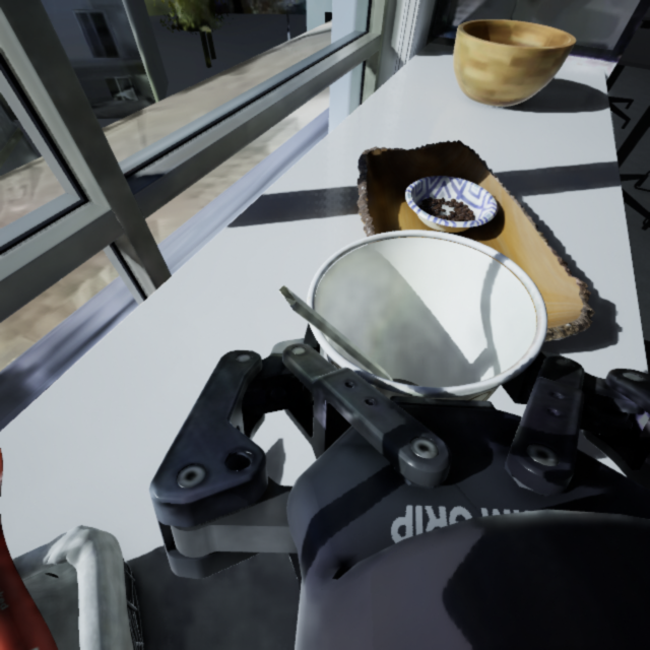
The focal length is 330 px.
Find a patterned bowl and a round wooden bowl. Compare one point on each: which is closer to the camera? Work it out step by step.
Patterned bowl: at (483, 205), depth ≈ 56.5 cm
Round wooden bowl: at (507, 71), depth ≈ 83.2 cm
Compare the depths: 56.5 < 83.2
Closer to the camera: patterned bowl
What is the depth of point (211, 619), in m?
0.266
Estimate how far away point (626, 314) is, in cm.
47.6
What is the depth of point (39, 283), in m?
0.451
